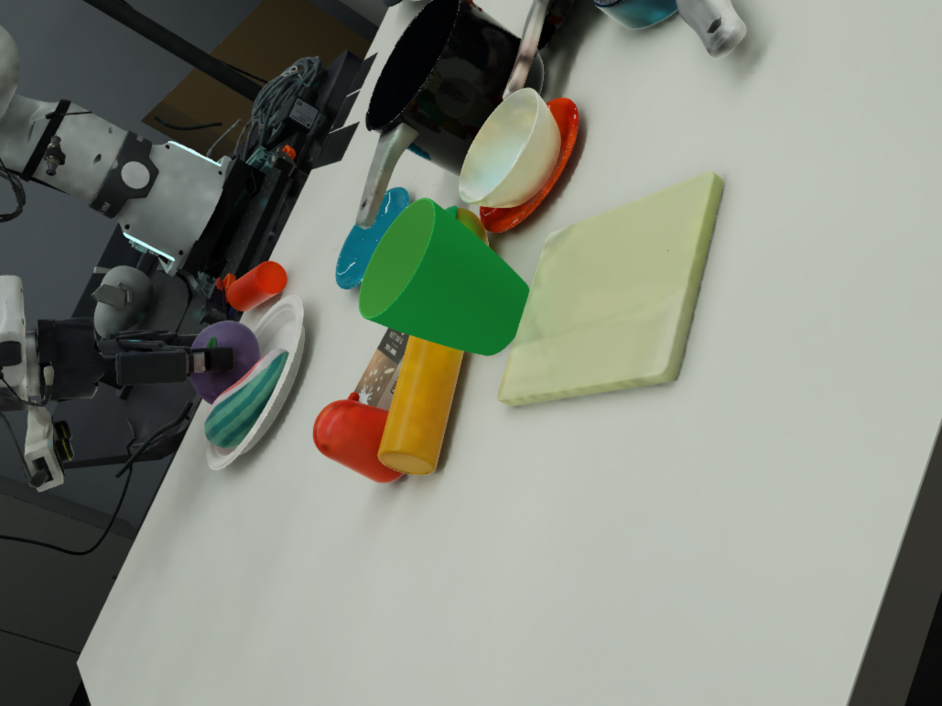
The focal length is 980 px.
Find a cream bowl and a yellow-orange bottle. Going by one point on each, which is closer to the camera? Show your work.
Cream bowl: pixel (502, 163), depth ≈ 65.7 cm
Yellow-orange bottle: pixel (424, 415), depth ≈ 57.1 cm
Compare the depths: 57.1 < 65.7
Closer to the camera: yellow-orange bottle
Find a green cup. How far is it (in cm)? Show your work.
Position in the image: (460, 307)
Opposite edges: (427, 340), (467, 228)
Apparent size = sqrt((467 - 427)^2 + (340 - 228)^2) = 119 px
True size ≈ 6.8 cm
Depth = focal length * true size / apparent size = 980 * 6.8 / 119 = 56.0 cm
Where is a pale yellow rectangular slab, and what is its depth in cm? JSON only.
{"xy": [580, 291], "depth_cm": 51.6}
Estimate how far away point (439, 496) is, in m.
0.562
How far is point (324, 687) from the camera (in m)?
0.575
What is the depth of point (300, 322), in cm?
86.5
